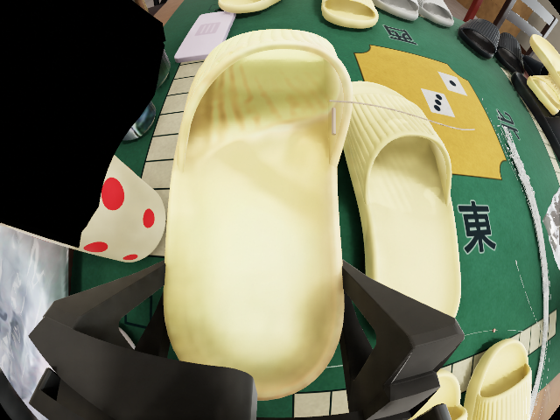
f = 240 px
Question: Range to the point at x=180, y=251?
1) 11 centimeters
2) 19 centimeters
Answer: 1

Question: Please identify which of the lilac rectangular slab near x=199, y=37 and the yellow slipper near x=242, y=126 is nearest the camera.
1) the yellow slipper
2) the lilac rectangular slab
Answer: 1

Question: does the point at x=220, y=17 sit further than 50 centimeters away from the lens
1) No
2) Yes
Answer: 1

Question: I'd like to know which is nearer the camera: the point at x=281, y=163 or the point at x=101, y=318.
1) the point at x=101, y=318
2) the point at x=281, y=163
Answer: 1

